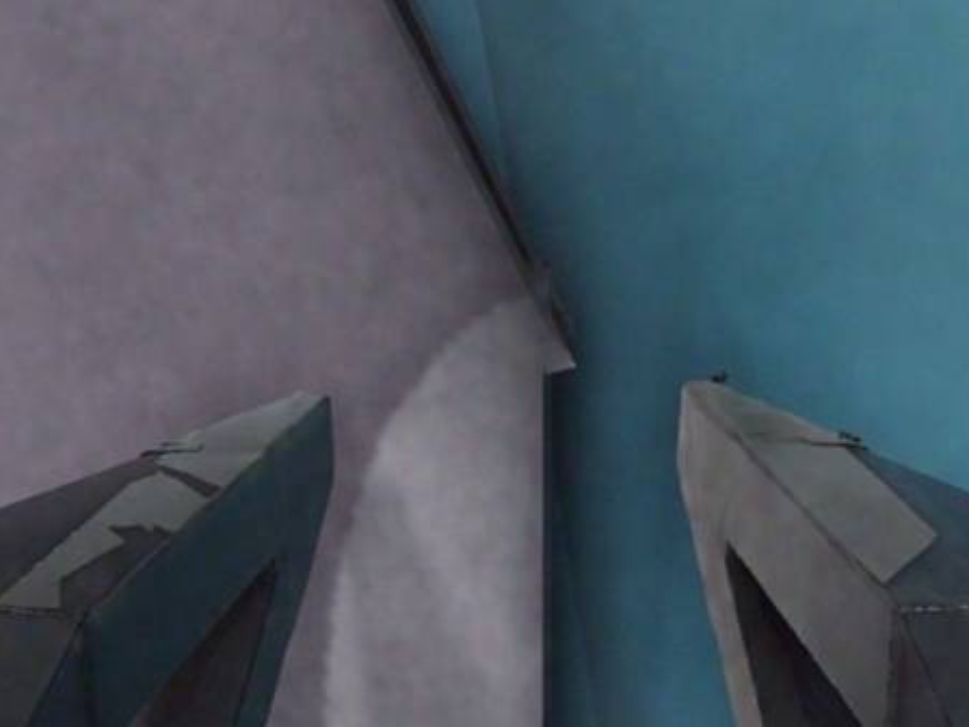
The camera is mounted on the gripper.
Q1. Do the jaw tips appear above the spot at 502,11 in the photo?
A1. no

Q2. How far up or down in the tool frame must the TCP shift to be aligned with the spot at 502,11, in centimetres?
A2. 3.1 up

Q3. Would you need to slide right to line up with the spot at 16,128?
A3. no

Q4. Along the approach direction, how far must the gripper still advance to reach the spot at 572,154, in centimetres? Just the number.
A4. 4.1

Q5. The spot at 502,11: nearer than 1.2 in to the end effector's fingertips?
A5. no

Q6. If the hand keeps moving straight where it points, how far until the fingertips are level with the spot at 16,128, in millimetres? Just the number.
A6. 25

